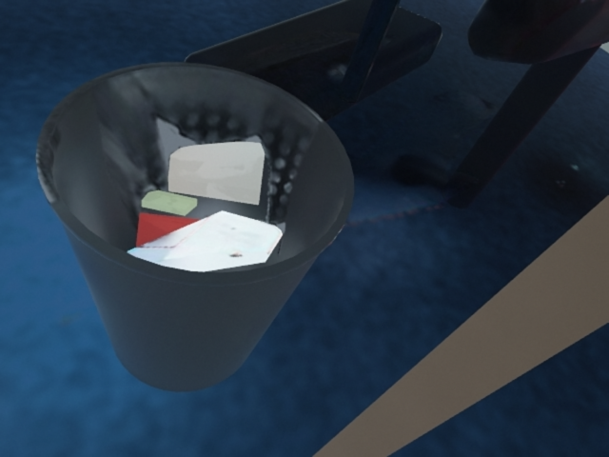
What is the range offset of the point at (x=231, y=140) behind the waste basket at (x=175, y=277)? Give it in cm.
Answer: 19.6 centimetres
is the point at (x=143, y=190) closer than 30 centimetres to the camera
Answer: no
Between the point at (x=218, y=83) and the point at (x=225, y=290), which is at greater depth?
Answer: the point at (x=218, y=83)
I'd like to know which is nearer the camera: the point at (x=134, y=71) or the point at (x=302, y=81).
Answer: the point at (x=134, y=71)
please estimate depth for the point at (x=182, y=279)
Give it in cm.
Answer: 27.2 centimetres
